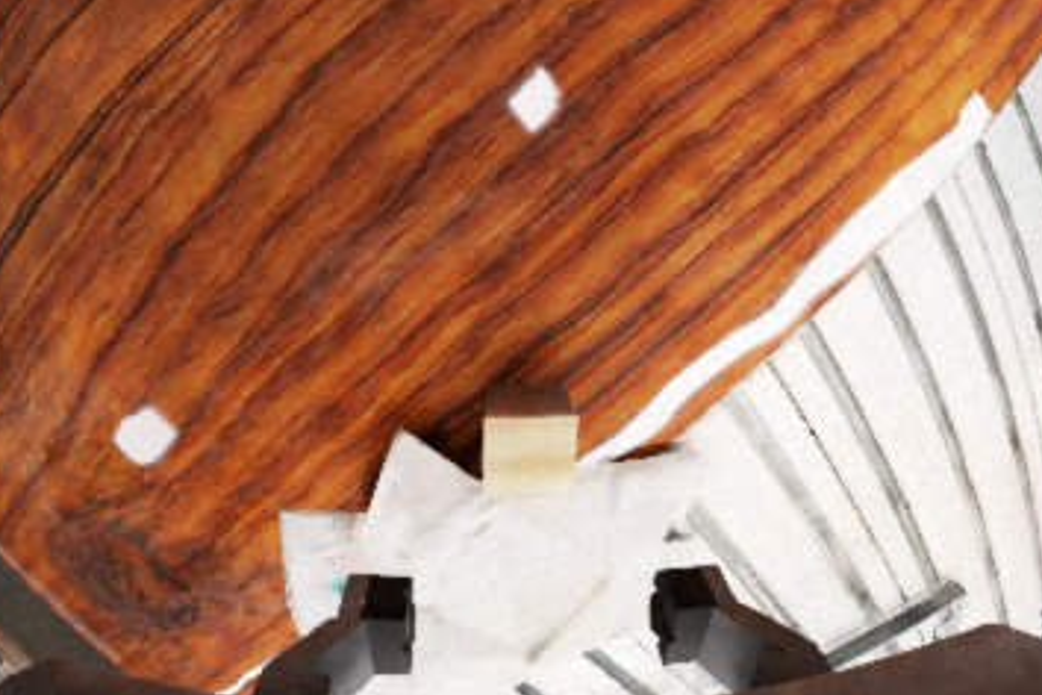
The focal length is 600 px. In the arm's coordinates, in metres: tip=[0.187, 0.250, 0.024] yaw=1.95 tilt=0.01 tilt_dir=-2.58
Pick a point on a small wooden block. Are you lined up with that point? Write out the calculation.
Small wooden block: pixel (525, 419)
Where the gripper would land: (518, 469)
Offset right in the image ~ 0.002 m
Offset up in the image ~ 0.018 m
Image right, in the arm's axes = (cos(yaw), sin(yaw)) = (cos(1.95), sin(1.95)) = (-0.370, 0.929)
Image up, in the arm's axes = (-sin(yaw), cos(yaw)) = (-0.929, -0.370)
Move = offset right * image right + offset up * image up = 0.002 * (-0.370, 0.929) + 0.018 * (-0.929, -0.370) = (-0.017, -0.005) m
Target = tip + move = (0.187, 0.250) + (-0.017, -0.005) = (0.170, 0.245) m
Length of the move = sqrt((-0.017)**2 + (-0.005)**2) = 0.018 m
Lined up (within 0.02 m)? 0.018 < 0.02, so yes
